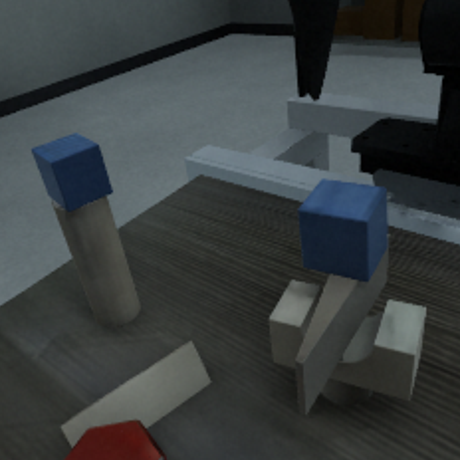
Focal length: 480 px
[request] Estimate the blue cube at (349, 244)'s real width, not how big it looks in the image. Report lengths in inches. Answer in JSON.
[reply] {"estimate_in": 1.6}
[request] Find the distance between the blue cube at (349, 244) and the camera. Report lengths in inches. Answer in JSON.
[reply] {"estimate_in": 7.6}
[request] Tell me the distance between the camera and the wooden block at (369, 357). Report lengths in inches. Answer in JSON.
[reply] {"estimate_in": 7.8}
